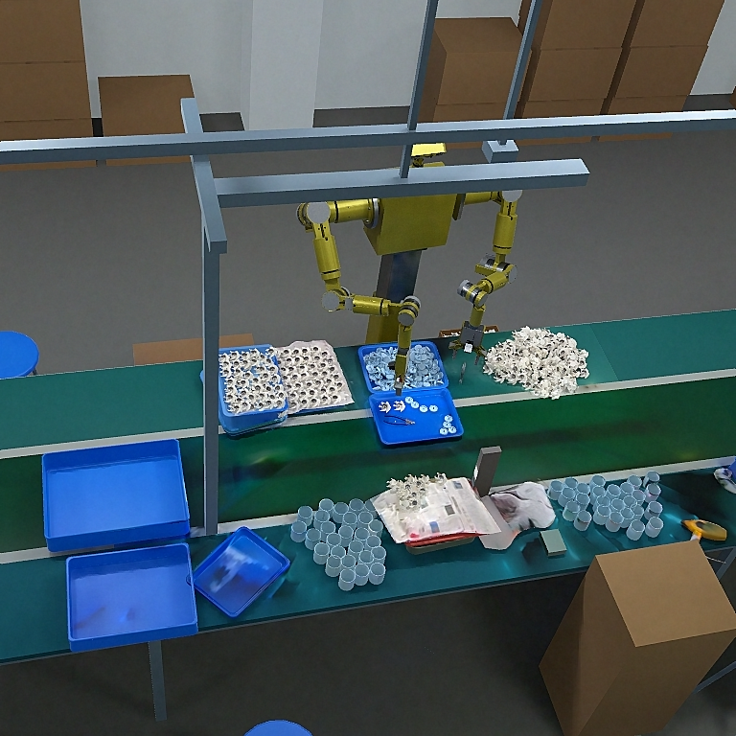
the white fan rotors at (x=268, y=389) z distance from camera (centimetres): 391
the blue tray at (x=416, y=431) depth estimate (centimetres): 394
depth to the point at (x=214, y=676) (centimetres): 396
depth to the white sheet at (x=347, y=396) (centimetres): 399
